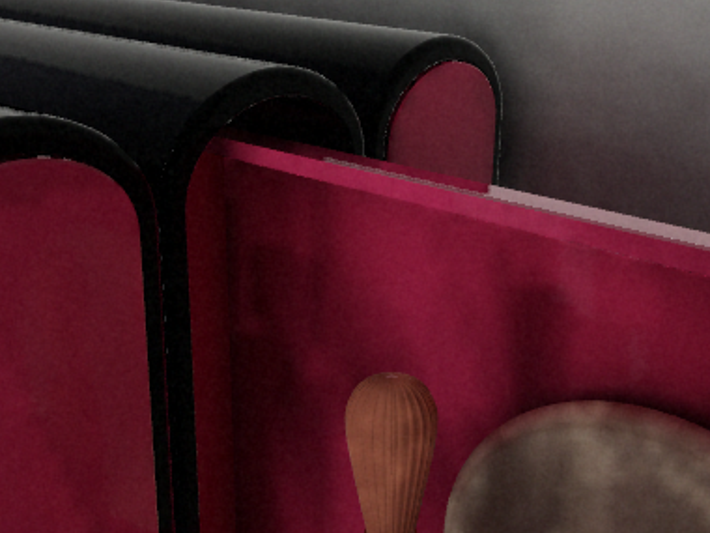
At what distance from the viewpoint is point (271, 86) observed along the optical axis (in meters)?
0.193

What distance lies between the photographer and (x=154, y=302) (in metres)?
0.182

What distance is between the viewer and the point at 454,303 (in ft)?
0.687

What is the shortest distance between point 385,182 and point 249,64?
47mm

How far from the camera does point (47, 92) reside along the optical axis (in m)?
0.205

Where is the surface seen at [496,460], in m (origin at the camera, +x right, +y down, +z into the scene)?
(0.029, 0.040, 0.202)

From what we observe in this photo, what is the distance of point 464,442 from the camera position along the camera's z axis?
0.219 metres

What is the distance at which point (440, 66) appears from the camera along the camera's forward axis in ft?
0.775

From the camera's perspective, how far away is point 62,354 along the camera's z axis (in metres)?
0.167

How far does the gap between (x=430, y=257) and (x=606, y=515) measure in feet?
0.205

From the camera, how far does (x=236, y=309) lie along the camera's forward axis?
25.5 cm

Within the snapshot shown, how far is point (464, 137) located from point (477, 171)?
13 mm

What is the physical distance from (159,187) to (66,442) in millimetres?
47

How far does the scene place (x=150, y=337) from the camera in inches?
7.24

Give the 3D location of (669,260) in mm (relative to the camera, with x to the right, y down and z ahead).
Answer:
(45, -1, 140)

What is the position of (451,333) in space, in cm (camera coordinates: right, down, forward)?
(2.1, 1.4, 21.2)
